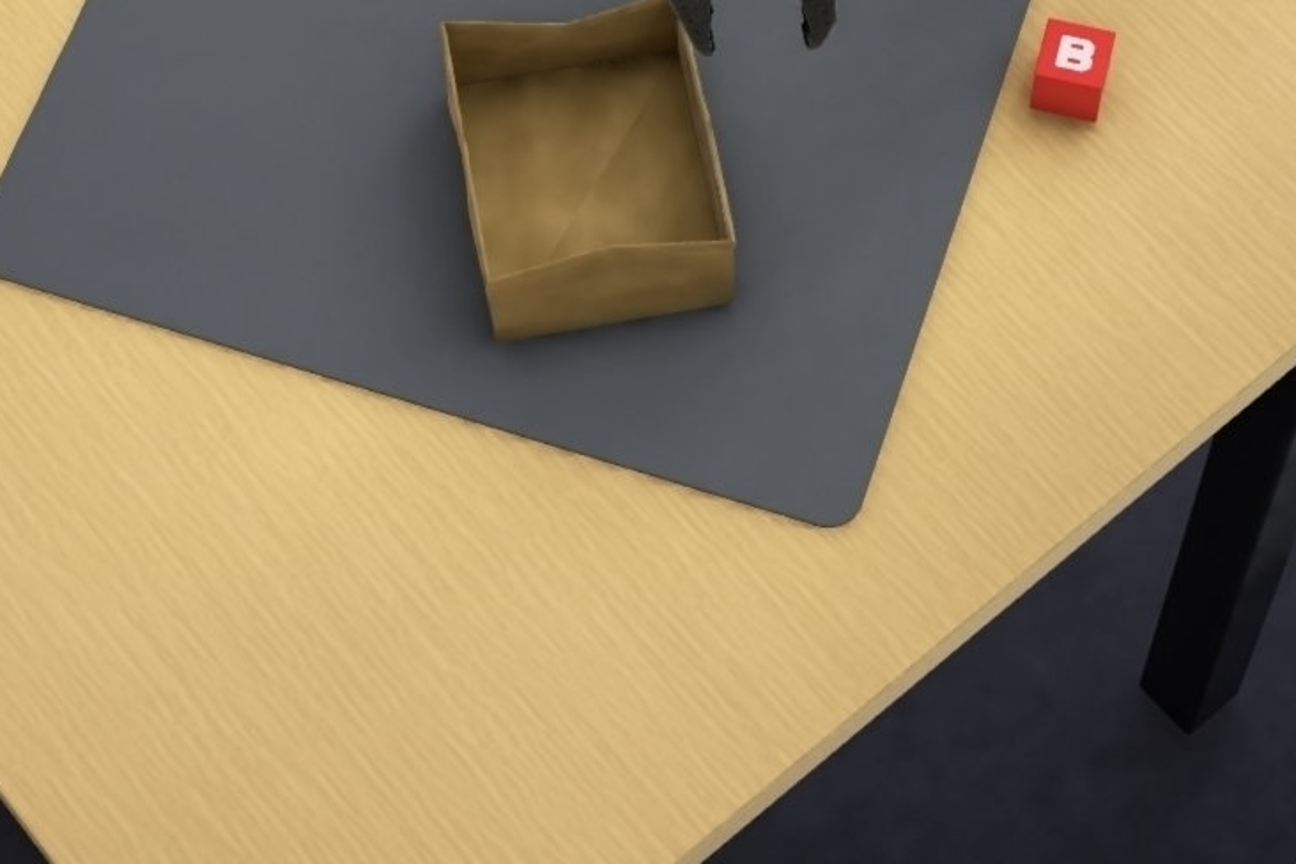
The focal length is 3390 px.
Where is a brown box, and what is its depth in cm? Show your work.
Position in the image: (592, 202)
Opposite edges: (565, 23), (618, 322)
Size in the image = √((618 − 565)² + (322 − 23)²) = 304 px
Physical size ≈ 13.0 cm
Distance from the camera = focal length × physical size / size in the image = 3390 × 13.0 / 304 = 145.0 cm
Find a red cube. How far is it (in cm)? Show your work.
Position in the image: (1077, 57)
Opposite edges: (1062, 115), (1082, 25)
Size in the image = √((1082 − 1062)² + (115 − 25)²) = 92 px
Physical size ≈ 4.0 cm
Distance from the camera = focal length × physical size / size in the image = 3390 × 4.0 / 92 = 147.4 cm
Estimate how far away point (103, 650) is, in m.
1.35
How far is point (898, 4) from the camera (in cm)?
148.0
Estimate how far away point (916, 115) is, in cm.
145.3
